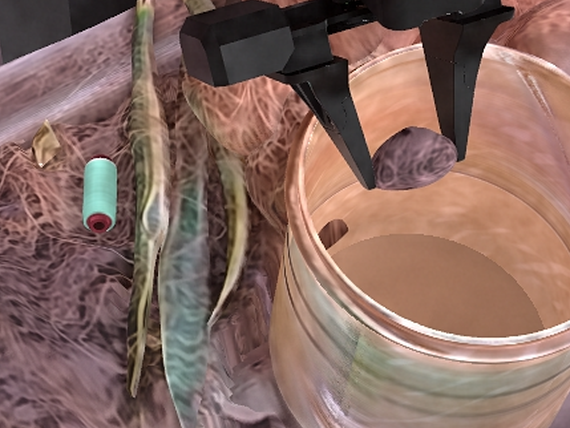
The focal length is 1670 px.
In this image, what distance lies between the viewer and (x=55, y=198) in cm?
101.4

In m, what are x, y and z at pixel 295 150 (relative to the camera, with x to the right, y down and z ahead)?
(0.005, -0.032, 0.847)

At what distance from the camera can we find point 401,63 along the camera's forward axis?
88.1 centimetres

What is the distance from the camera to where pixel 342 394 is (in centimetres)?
88.6

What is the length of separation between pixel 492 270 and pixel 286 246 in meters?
0.188

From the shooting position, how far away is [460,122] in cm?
80.7

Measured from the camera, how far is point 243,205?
3.286 ft

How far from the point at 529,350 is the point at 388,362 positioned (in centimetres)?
7.2

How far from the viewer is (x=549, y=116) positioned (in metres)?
0.907

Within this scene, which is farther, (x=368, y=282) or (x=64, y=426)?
(x=368, y=282)

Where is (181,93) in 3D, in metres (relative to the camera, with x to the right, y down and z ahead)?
(-0.065, -0.076, 1.054)

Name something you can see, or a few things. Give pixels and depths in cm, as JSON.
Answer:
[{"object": "narrow snake plant leaf", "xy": [145, 79], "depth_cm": 106.5}, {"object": "curved snake plant leaf", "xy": [234, 202], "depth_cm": 100.1}, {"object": "broad snake plant leaf", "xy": [193, 317], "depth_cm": 97.4}, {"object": "green thread spool", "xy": [93, 176], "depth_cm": 101.2}]

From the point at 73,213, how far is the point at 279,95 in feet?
0.487

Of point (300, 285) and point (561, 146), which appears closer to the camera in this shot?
point (300, 285)

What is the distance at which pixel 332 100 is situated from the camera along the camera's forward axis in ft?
2.557

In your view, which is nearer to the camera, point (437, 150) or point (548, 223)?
point (437, 150)

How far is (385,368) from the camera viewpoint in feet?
2.741

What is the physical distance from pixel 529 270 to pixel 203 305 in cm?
20.0
